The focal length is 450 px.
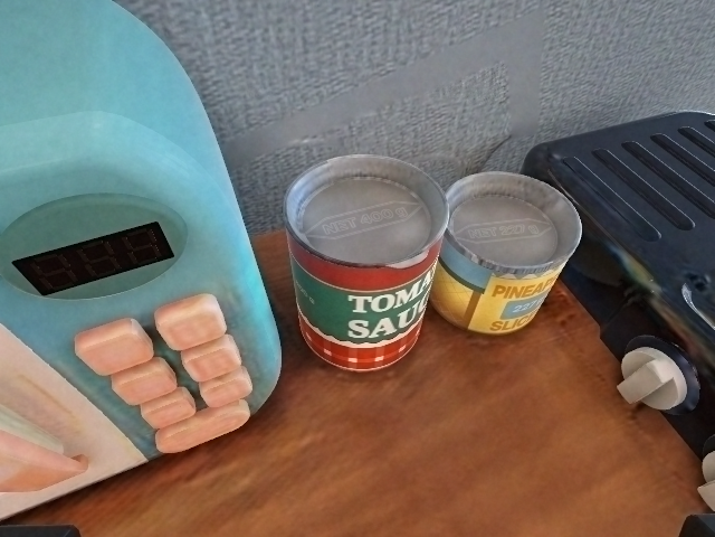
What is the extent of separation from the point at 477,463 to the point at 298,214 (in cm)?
13.4

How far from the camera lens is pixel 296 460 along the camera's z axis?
0.196 metres

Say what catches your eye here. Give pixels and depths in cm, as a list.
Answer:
- stove knob (648, 365): 19.5 cm
- tomato sauce can (349, 308): 18.0 cm

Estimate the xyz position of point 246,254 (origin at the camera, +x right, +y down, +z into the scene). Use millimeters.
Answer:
(-33, -4, 131)

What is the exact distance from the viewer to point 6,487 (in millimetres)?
140

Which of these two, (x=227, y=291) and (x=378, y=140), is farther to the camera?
(x=378, y=140)

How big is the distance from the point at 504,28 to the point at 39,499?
312mm

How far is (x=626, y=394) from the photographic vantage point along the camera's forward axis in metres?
0.212

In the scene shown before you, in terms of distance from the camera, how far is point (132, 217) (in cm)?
9.9

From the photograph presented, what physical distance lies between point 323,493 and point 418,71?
216mm

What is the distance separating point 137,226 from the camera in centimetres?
10.1

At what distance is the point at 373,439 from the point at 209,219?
0.135m

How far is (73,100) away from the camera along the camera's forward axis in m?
0.094

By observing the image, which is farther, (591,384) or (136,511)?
(591,384)

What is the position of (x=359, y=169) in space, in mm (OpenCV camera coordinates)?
(1, -45, 202)

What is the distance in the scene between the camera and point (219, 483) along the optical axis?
190 millimetres

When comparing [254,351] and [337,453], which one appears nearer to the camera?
[254,351]

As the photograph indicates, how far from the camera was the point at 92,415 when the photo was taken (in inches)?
5.91
